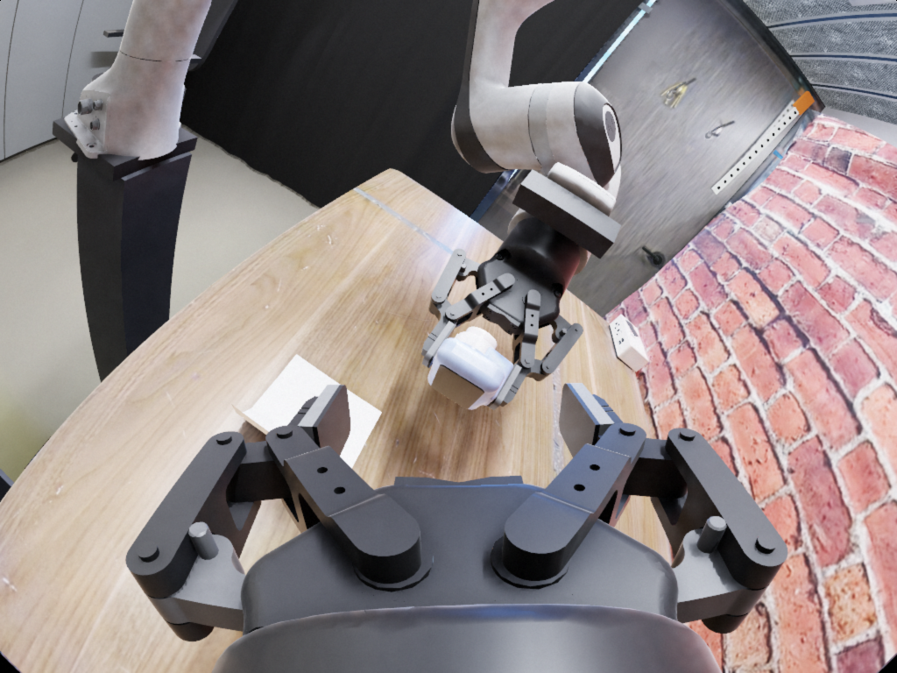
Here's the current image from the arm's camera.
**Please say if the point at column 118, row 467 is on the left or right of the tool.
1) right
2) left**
2

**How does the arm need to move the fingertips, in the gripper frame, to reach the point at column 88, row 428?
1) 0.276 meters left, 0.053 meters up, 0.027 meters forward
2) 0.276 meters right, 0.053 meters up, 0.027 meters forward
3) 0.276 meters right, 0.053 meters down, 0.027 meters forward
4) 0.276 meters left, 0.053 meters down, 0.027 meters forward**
4

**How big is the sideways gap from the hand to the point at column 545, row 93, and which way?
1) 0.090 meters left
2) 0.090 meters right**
2

